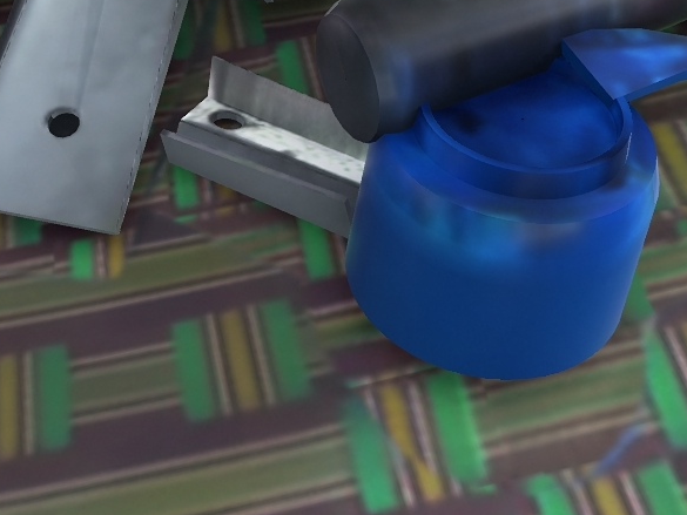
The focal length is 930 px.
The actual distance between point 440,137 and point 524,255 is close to three centimetres.
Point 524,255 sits twenty centimetres from the camera.
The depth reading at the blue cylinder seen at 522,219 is nineteen centimetres.
